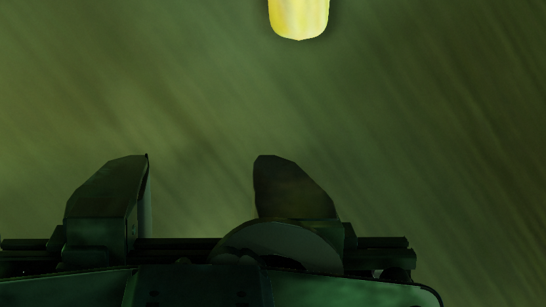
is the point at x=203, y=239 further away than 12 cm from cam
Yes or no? yes
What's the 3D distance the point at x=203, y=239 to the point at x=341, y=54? about 9.7 cm
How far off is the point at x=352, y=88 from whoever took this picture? about 24.1 cm
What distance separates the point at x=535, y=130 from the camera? about 26.2 cm
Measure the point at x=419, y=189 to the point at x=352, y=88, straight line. about 4.6 cm
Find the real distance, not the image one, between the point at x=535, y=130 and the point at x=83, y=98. about 16.1 cm
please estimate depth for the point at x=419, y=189 about 25.7 cm
